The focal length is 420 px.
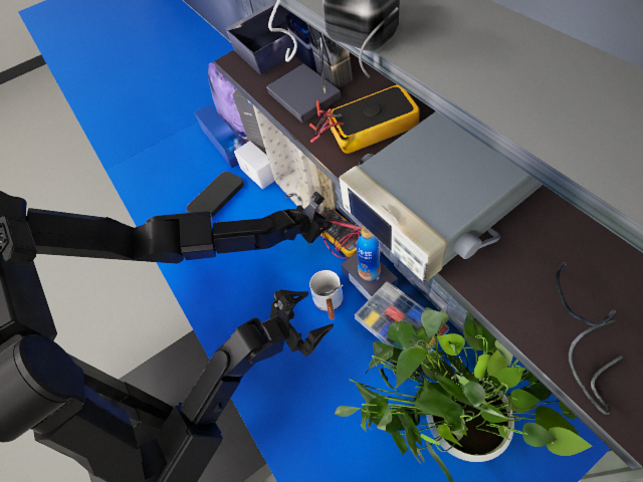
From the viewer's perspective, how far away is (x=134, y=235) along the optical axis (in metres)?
1.04

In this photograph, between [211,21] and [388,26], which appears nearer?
[388,26]

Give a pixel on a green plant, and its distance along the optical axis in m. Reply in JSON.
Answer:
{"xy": [484, 423], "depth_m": 0.882}

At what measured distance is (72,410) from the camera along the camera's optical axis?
0.66 m

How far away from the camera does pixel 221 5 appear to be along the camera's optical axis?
1808 millimetres

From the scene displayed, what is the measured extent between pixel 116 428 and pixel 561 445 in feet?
2.52

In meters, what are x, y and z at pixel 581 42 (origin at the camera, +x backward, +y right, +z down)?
(-0.618, 0.385, -0.294)

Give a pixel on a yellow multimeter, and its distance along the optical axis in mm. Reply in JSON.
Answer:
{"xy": [381, 122], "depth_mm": 823}

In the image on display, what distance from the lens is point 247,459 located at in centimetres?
143.9

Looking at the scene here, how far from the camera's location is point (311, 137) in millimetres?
897

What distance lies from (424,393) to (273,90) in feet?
2.42

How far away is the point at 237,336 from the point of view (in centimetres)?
85.4

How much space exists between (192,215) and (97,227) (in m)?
0.21

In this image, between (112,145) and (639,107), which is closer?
(639,107)

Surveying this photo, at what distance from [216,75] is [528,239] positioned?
3.832 ft

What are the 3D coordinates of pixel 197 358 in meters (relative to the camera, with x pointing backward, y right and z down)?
(-1.660, -0.494, 0.470)

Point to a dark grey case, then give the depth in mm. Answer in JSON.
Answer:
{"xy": [231, 187], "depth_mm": 1430}

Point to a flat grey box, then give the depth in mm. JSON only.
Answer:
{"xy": [300, 88], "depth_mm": 951}

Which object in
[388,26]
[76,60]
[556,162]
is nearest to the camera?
[556,162]

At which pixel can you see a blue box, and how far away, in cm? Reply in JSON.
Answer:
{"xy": [219, 137], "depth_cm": 148.1}

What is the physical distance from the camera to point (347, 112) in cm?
85.3

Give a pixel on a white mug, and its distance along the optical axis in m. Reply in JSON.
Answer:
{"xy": [329, 303], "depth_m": 1.075}

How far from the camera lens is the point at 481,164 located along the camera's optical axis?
66.6cm
